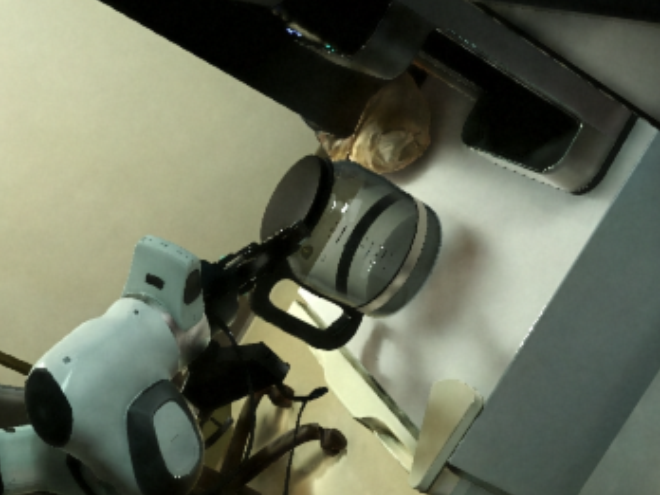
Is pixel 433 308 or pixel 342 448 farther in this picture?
pixel 342 448

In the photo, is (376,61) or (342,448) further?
(342,448)

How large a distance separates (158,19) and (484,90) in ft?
1.357

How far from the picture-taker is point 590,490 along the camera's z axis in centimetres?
116.0

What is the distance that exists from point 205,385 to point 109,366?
0.151 m

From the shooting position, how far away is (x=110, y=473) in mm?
1047

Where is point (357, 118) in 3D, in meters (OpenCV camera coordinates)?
(0.035, -0.166, 1.539)

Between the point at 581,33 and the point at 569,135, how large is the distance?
539 mm

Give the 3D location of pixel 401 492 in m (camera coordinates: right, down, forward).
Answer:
(0.156, 0.542, 2.698)

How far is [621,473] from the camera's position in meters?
1.138

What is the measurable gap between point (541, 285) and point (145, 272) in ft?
1.212

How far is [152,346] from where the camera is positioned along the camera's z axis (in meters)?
1.069

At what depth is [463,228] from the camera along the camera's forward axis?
1296 millimetres

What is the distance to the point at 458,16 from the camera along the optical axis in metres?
1.038

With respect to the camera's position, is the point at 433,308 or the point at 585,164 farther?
the point at 433,308

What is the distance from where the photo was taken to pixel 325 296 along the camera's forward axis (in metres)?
1.319

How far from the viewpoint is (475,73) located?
4.138 feet
